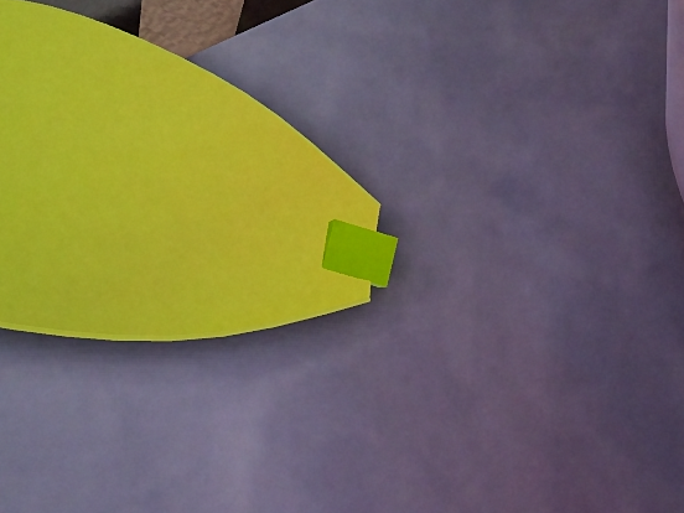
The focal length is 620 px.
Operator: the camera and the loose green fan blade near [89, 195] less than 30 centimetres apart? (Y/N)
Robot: Y
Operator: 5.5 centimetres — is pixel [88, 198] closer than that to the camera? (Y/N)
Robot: N
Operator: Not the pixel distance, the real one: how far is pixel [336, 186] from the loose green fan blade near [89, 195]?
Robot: 6.1 centimetres
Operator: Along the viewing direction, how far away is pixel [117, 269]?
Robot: 12.9 centimetres
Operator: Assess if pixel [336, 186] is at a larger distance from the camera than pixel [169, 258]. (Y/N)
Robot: Y
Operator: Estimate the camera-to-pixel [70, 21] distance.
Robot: 14.7 centimetres
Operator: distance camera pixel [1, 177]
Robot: 13.2 centimetres
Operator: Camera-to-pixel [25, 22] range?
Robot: 14.4 centimetres
